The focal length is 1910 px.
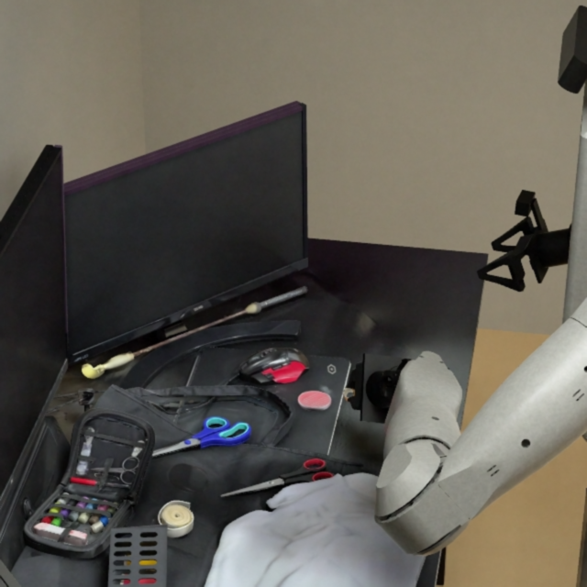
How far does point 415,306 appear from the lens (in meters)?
3.373

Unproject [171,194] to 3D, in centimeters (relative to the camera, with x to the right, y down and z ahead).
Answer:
(-19.5, -15.7, 303.2)

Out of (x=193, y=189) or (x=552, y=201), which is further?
(x=552, y=201)

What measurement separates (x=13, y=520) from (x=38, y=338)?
27.7 cm

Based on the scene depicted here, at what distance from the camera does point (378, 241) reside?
181.24 inches

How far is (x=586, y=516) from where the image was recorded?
2.749m

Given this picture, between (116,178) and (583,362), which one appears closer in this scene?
(583,362)

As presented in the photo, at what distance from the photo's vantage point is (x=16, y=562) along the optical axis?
2.712 meters

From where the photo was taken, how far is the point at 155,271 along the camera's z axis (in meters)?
3.077

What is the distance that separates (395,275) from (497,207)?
1.092 m

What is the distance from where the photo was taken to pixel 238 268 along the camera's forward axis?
319.6 centimetres

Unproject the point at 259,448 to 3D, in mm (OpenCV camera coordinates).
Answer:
(-54, 244, 2990)

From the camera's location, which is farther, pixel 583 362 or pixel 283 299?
pixel 283 299

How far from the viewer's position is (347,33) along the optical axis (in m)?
4.333

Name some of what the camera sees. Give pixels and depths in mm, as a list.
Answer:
- cream roll (181, 515): 2791 mm
- wand (254, 309): 3327 mm
- black sewing kit case (106, 449): 2854 mm
- blue scissors (207, 437): 2983 mm
- monitor (133, 276): 3051 mm
- thread spool box (151, 541): 2659 mm

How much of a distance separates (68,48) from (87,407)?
1.044 metres

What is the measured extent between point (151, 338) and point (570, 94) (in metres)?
1.463

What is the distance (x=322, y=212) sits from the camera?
458.7cm
